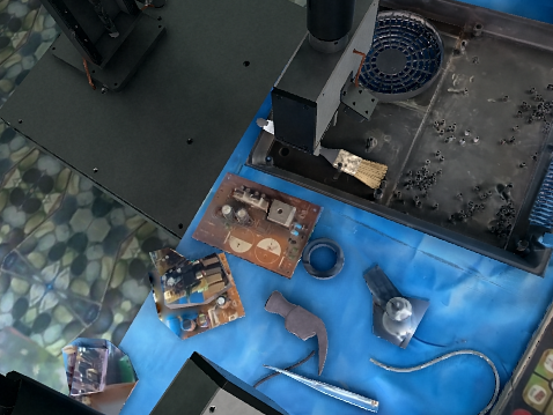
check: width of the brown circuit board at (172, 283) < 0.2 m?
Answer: Yes
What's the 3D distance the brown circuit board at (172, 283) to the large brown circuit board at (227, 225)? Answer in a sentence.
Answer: I get 0.105 m.
